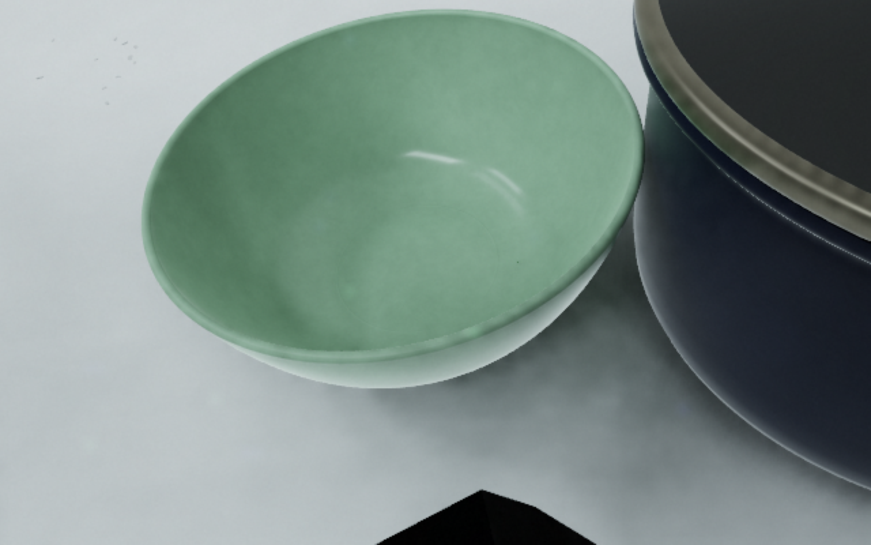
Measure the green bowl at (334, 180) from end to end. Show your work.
Physical size ~ 12.5 cm
Opposite edges: (143, 198), (635, 198)
Apparent size = 635 - 143 = 492 px
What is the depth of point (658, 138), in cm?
15.3
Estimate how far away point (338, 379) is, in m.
0.149
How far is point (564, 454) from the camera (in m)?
0.177
